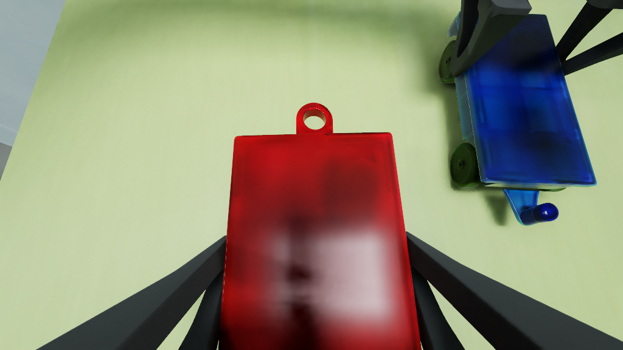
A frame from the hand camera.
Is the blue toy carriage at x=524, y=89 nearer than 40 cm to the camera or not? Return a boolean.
True
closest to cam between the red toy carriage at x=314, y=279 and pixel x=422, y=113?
The red toy carriage at x=314, y=279
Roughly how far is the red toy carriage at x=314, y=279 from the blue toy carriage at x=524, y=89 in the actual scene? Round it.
21 cm
